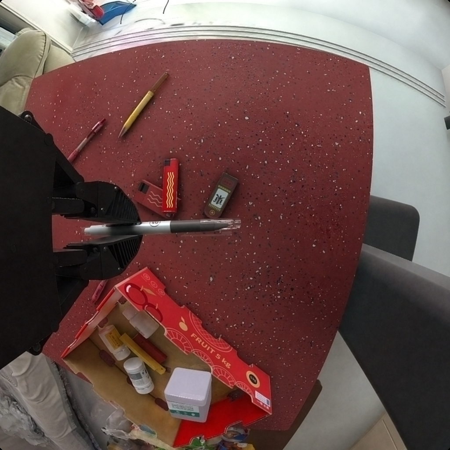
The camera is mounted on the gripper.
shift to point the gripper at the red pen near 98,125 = left by 5.8 inches, up by 7.0 inches
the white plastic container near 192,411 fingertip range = 12.8 inches
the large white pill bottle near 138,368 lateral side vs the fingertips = left
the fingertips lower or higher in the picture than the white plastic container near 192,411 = higher
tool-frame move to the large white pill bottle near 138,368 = left by 3.4 inches, down by 10.2 inches, forward by 5.4 inches
